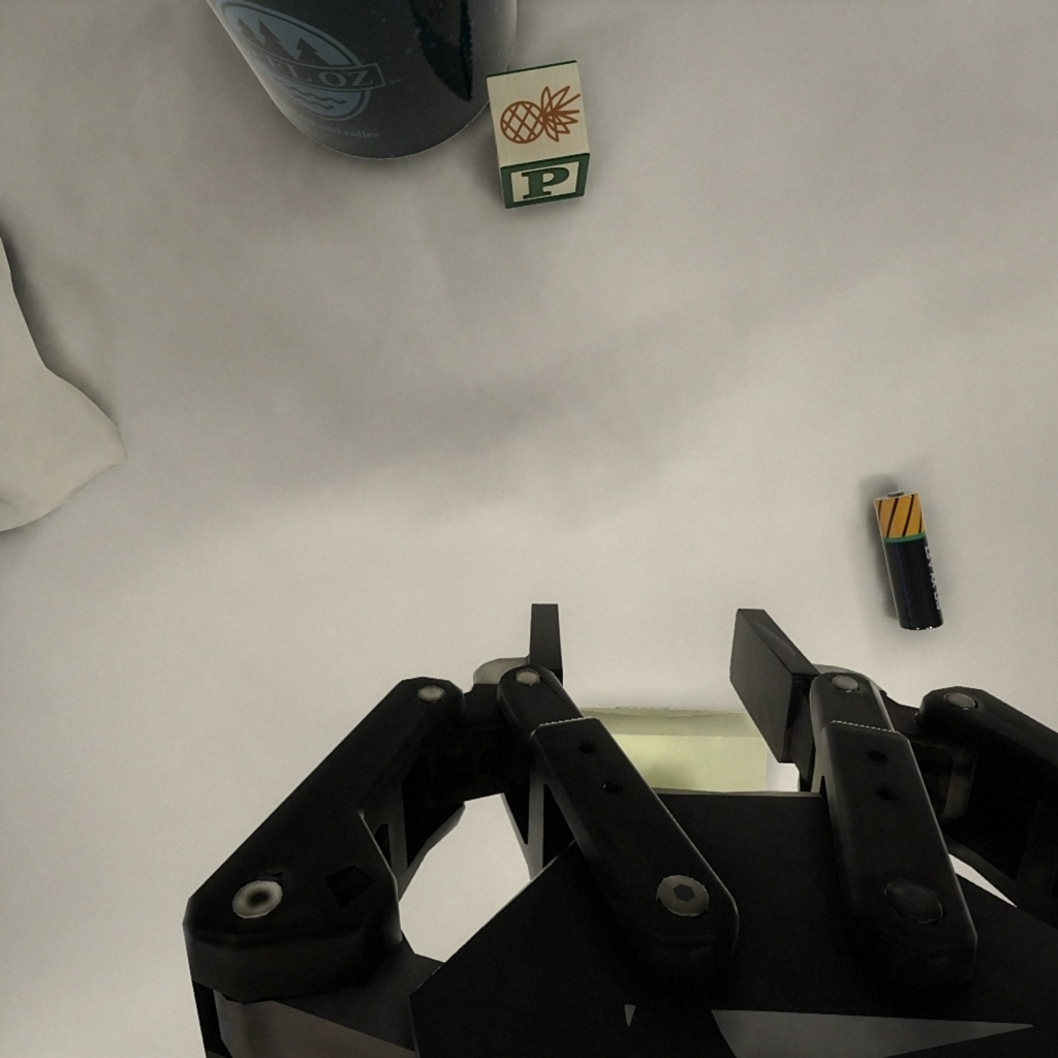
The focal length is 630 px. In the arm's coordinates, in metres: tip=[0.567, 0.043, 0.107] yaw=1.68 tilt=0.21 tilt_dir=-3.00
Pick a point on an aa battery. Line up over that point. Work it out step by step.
Aa battery: pixel (910, 597)
Where the gripper would land: (612, 591)
Offset right in the image ≈ 0.106 m
Offset up in the image ≈ 0.002 m
Image right, in the arm's axes = (cos(yaw), sin(yaw)) = (cos(1.68), sin(1.68)) = (-0.109, 0.994)
Image up, in the arm's axes = (-sin(yaw), cos(yaw)) = (-0.994, -0.109)
Move = offset right × image right + offset up × image up = 0.106 × (-0.109, 0.994) + 0.002 × (-0.994, -0.109) = (-0.014, 0.105) m
Target = tip + move = (0.567, 0.043) + (-0.014, 0.105) = (0.553, 0.148) m
Distance to move = √((-0.014)² + 0.105²) = 0.106 m
Lined up before the move (within 0.02 m)? 0.106 ≥ 0.02, so no
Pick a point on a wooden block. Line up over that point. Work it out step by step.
Wooden block: pixel (536, 135)
Where the gripper would land: (612, 591)
Offset right in the image ≈ -0.032 m
Offset up in the image ≈ 0.152 m
Image right, in the arm's axes = (cos(yaw), sin(yaw)) = (cos(1.68), sin(1.68)) = (-0.109, 0.994)
Image up, in the arm's axes = (-sin(yaw), cos(yaw)) = (-0.994, -0.109)
Move = offset right × image right + offset up × image up = -0.032 × (-0.109, 0.994) + 0.152 × (-0.994, -0.109) = (-0.148, -0.048) m
Target = tip + move = (0.567, 0.043) + (-0.148, -0.048) = (0.419, -0.005) m
Distance to move = √((-0.148)² + (-0.048)²) = 0.156 m
Lined up before the move (within 0.02 m)? 0.156 ≥ 0.02, so no
